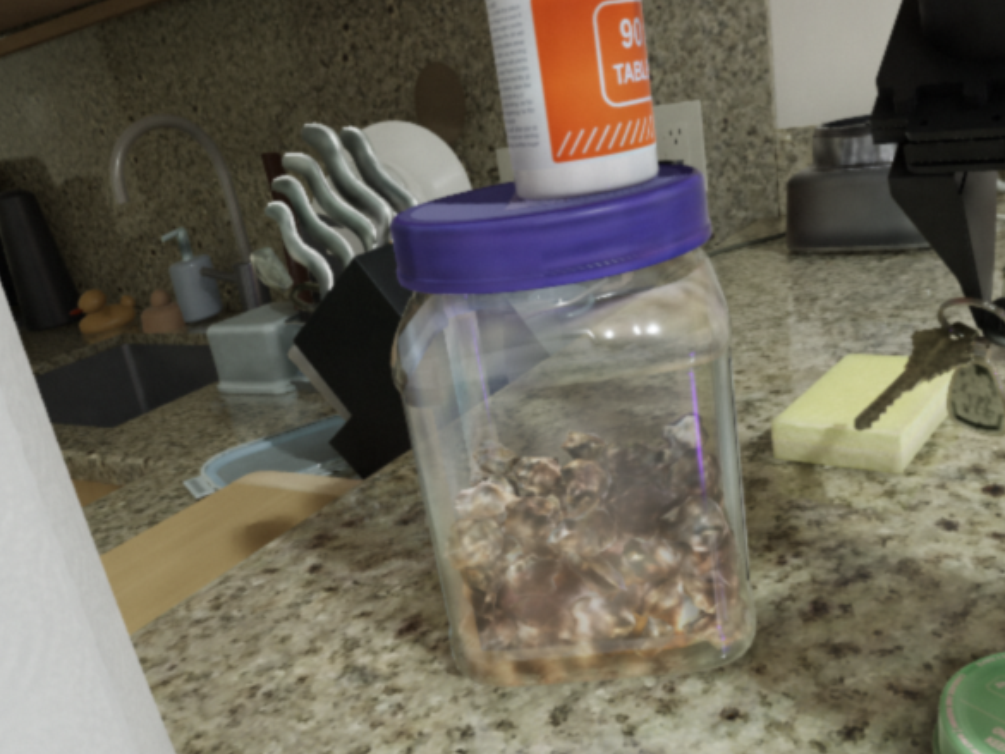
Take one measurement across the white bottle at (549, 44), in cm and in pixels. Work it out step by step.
Actual span ≈ 4.9 cm
Edge pixels: (493, 52), (644, 31)
Span in pixels = sqrt((644 - 493)^2 + (52 - 31)^2) = 152 px
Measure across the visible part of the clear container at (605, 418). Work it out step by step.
Actual span ≈ 10.9 cm
Edge pixels: (424, 501), (740, 452)
Span in pixels = sqrt((740 - 424)^2 + (501 - 452)^2) = 320 px
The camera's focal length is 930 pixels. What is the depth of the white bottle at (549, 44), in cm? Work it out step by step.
Depth = focal length * actual span / span in pixels = 930 * 4.9 / 152 = 30.0 cm
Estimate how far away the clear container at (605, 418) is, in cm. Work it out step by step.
Depth = focal length * actual span / span in pixels = 930 * 10.9 / 320 = 31.7 cm
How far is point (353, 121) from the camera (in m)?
1.448
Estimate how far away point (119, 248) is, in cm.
184.9
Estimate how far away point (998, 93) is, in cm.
28.0
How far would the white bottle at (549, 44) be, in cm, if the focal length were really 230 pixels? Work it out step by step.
Depth = focal length * actual span / span in pixels = 230 * 4.9 / 152 = 7.4 cm
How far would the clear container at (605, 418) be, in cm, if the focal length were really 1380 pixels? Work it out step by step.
Depth = focal length * actual span / span in pixels = 1380 * 10.9 / 320 = 47.0 cm
